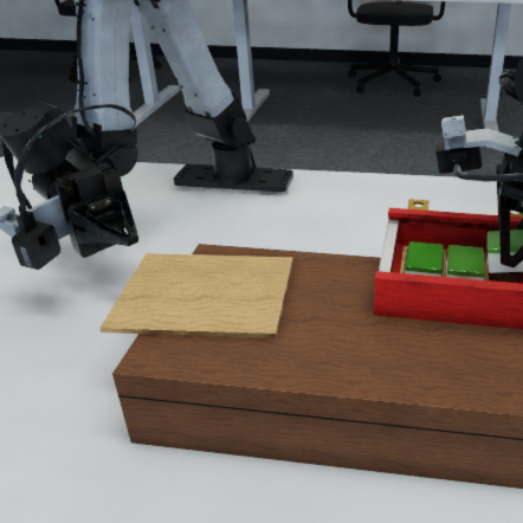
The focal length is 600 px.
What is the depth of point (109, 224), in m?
0.715
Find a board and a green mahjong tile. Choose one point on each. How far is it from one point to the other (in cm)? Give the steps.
Board: pixel (243, 285), depth ≈ 62.9 cm
Green mahjong tile: pixel (495, 251), depth ≈ 58.7 cm
Difference across the image ≈ 25.6 cm
Depth difference = 62.9 − 58.7 = 4.2 cm
Total distance = √(difference across the image² + depth difference²) = √(25.6² + 4.2²) = 25.9 cm
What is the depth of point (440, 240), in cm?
69.3
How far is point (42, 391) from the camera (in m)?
0.632
